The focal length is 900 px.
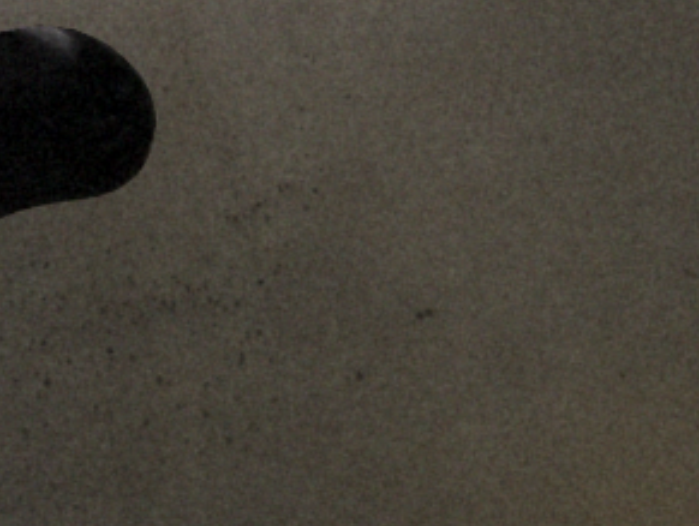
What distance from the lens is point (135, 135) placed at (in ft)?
0.43

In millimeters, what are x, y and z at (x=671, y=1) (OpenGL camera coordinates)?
(78, 63, -219)

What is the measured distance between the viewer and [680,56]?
0.21 metres

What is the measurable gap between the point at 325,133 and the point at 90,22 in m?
0.07

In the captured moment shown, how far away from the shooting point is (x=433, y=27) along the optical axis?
220mm

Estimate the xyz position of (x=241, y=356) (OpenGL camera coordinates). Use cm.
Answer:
(-2.1, -1.9, -17.9)

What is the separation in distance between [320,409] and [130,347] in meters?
0.04

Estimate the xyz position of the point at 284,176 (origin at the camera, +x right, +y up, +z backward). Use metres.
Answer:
(-0.013, 0.018, -0.201)

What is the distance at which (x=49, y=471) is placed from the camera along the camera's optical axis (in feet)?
0.56

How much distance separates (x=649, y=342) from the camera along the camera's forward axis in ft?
0.56

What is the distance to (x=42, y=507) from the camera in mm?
167

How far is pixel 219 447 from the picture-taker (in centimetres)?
17.0

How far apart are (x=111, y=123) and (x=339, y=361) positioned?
0.07m

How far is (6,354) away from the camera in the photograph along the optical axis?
0.606 feet

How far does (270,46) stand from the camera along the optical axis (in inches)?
8.69
